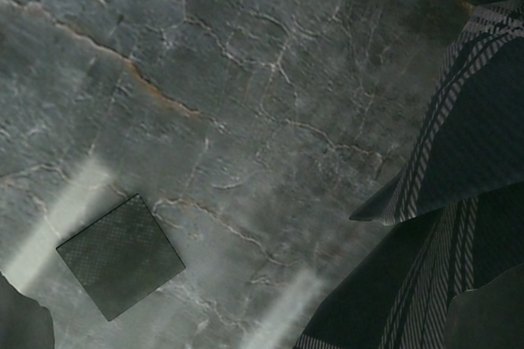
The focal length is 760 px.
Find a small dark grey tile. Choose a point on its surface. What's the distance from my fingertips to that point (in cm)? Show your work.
Where the fingertips would meet: at (246, 293), depth ~ 10.8 cm
Small dark grey tile: at (128, 268), depth ~ 28.7 cm
Ahead = object depth - fingertip depth = 28.7 - 10.8 = 17.9 cm
Right of the fingertips ~ -4.1 cm
Down from the fingertips ~ 1.0 cm
Total distance = sqrt(ahead**2 + right**2 + down**2) = sqrt(17.9**2 + (-4.1)**2 + 1.0**2) = 18.4 cm
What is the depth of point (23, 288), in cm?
27.6
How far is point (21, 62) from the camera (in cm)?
25.4
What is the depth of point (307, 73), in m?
0.296
